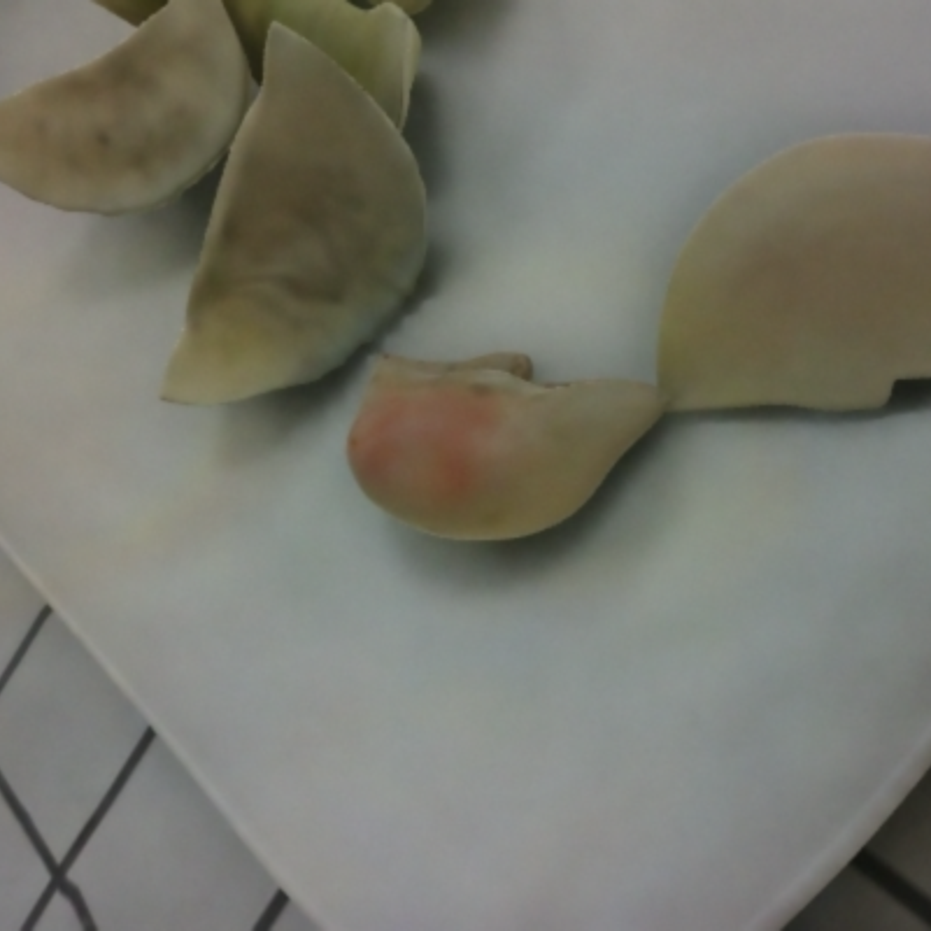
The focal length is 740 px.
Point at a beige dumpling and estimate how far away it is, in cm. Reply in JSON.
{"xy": [829, 275], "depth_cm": 7.9}
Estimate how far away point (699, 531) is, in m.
0.095
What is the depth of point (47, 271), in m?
0.164
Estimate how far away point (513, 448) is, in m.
0.087
